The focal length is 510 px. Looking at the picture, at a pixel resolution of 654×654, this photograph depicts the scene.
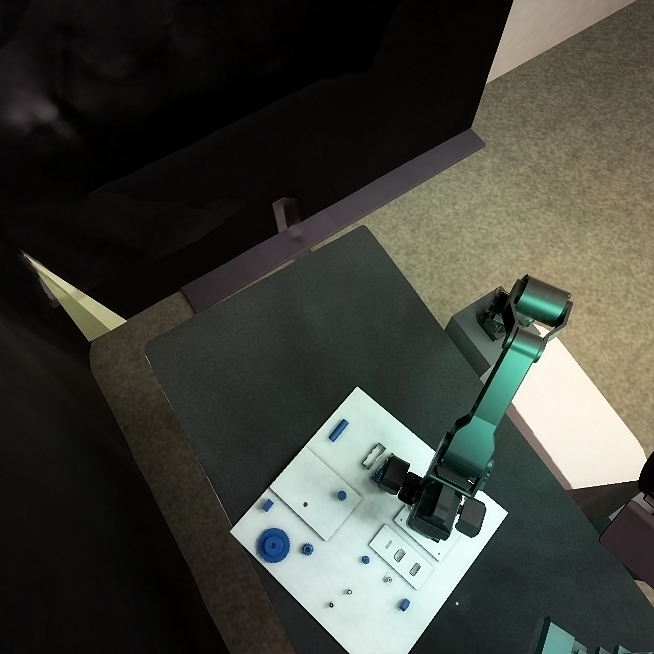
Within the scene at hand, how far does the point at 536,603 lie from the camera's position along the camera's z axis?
3.078 ft

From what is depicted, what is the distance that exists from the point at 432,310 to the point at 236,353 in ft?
3.799

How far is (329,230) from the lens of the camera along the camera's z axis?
2.209 m

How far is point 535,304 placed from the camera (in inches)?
28.80

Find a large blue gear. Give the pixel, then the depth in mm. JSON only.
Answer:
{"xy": [268, 552], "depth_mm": 954}

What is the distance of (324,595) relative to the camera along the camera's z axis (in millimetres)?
945

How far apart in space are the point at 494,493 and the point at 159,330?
1.511 m

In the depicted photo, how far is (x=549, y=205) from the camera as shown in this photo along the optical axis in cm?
225.2

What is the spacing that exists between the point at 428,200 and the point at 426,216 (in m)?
0.089

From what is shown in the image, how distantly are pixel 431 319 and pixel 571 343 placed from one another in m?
1.151

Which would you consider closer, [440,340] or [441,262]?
[440,340]

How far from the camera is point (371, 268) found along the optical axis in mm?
1191

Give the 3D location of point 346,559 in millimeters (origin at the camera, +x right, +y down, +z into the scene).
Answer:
(36, 440, 966)

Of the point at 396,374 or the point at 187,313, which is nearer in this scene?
the point at 396,374

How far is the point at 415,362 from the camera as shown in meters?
1.107

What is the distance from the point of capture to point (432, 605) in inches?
36.80

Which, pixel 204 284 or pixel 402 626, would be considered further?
pixel 204 284

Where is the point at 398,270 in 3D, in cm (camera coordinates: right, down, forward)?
(16.6, -13.3, 118.8)
